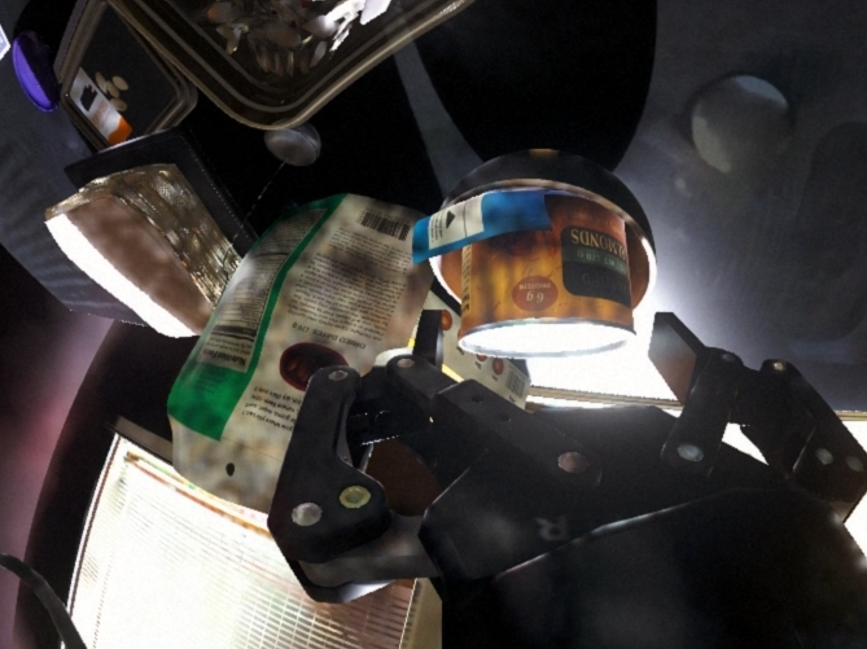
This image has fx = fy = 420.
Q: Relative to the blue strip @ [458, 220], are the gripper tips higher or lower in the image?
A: lower
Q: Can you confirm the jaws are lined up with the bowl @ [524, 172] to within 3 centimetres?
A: no
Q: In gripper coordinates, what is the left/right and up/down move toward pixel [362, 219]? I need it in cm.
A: 10.1 to the left, 2.3 up
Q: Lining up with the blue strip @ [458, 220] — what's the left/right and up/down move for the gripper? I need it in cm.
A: 3.6 to the left, 4.0 up
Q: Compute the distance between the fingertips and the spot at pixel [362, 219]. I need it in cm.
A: 14.9
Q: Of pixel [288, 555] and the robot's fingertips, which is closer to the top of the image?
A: the robot's fingertips
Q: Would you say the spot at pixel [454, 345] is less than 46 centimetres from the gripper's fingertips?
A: yes
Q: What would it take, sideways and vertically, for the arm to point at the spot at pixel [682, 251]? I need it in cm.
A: 10.6 to the right, 0.6 up
